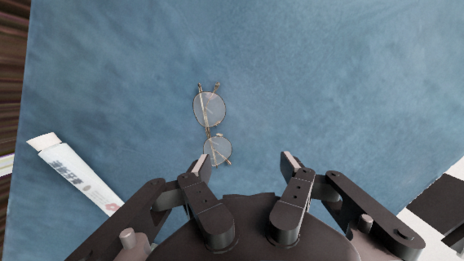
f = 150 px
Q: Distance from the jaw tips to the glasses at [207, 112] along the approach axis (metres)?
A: Something like 0.098 metres.
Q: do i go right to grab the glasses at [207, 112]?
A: no
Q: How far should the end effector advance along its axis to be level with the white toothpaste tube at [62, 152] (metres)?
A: It's 0.104 metres.
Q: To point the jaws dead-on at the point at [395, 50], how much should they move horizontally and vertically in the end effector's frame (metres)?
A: 0.233 metres right and 0.123 metres up should do it.
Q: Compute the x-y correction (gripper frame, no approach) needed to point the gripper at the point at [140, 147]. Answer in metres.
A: The sideways and vertical offset from the gripper's axis to the point at [140, 147] is 0.181 metres left and 0.027 metres down.
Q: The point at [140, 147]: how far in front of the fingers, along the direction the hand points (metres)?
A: Still 0.121 metres.
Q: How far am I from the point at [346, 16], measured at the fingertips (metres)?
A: approx 0.249 metres
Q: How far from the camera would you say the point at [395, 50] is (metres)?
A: 0.233 metres, roughly.
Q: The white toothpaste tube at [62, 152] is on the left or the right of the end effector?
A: left
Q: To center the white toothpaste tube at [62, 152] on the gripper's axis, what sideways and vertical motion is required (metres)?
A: To line the gripper up with the white toothpaste tube at [62, 152] in its own frame, it should move 0.292 metres left and 0.026 metres down.
